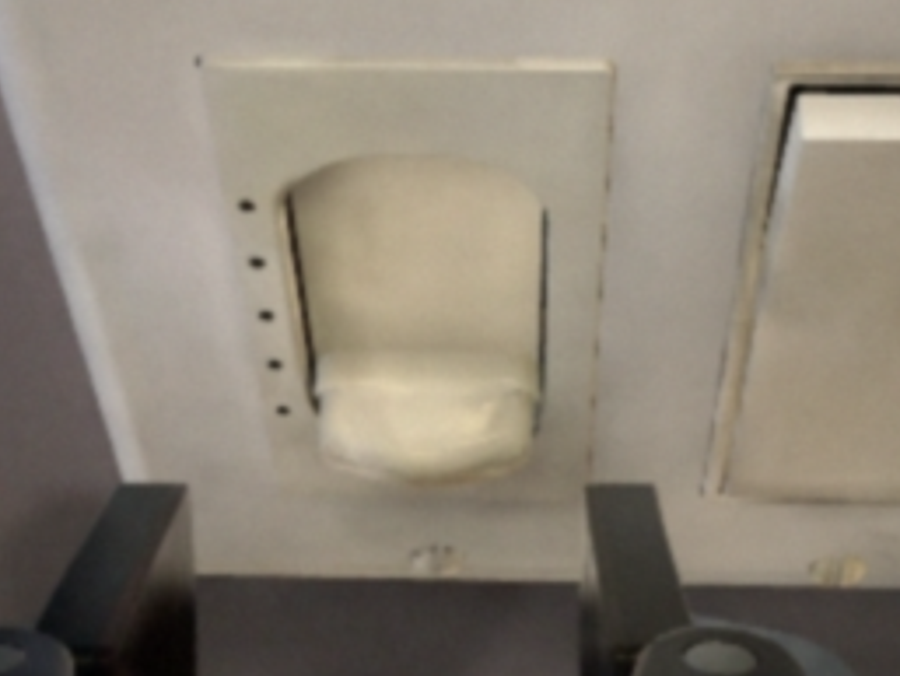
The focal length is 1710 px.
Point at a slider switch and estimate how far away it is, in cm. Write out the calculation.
Position in the image: (481, 432)
Endpoints: (319, 418), (538, 418)
Apparent size = 538 - 319 = 219 px
Physical size ≈ 2.1 cm
Distance from the camera = focal length * physical size / apparent size = 1710 * 2.1 / 219 = 16.4 cm
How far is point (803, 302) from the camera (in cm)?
15.6
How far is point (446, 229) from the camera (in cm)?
15.6
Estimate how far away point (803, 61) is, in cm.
13.6
